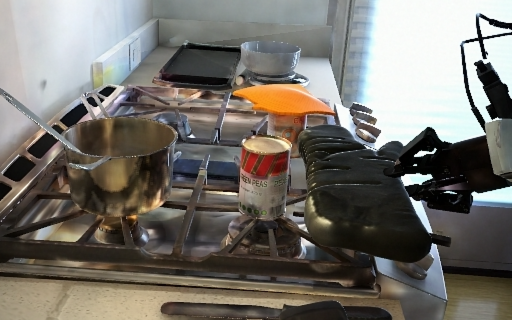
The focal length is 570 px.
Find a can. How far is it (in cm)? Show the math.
Position in the image: (257, 157)
Endpoints: (262, 220), (266, 135)
Size in the image = √((266 − 262)² + (220 − 135)²) = 85 px
Actual size ≈ 13.1 cm
Depth = focal length × actual size ÷ size in the image = 570 × 13.1 ÷ 85 = 87.8 cm
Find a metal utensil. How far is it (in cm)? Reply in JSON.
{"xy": [38, 120], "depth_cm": 78.8}
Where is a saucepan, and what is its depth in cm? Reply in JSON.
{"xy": [149, 142], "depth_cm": 94.0}
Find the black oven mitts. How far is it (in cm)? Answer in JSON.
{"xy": [358, 191], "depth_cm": 77.5}
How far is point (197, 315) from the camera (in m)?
0.71
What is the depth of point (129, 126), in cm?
93.7
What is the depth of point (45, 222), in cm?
81.0
